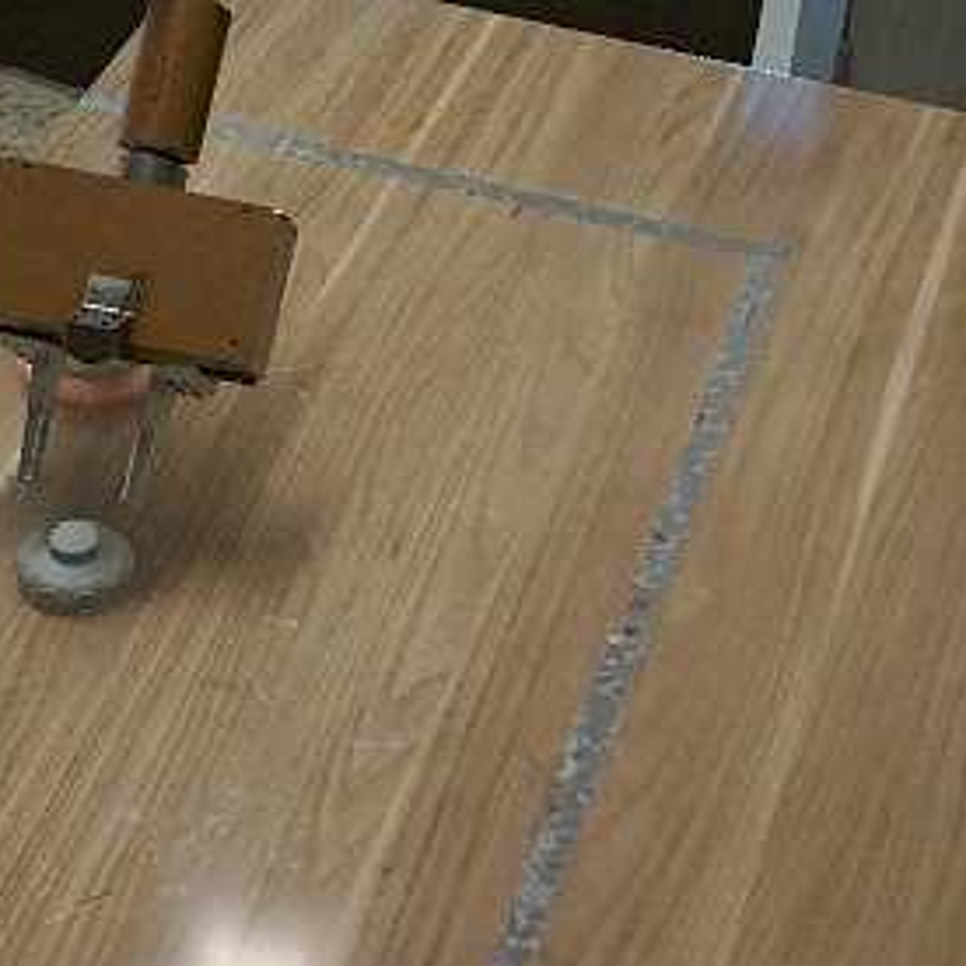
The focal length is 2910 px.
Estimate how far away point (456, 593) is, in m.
1.544
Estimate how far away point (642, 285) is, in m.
1.775
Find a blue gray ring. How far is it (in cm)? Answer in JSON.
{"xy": [85, 568], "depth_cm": 151.1}
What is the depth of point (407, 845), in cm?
140.0
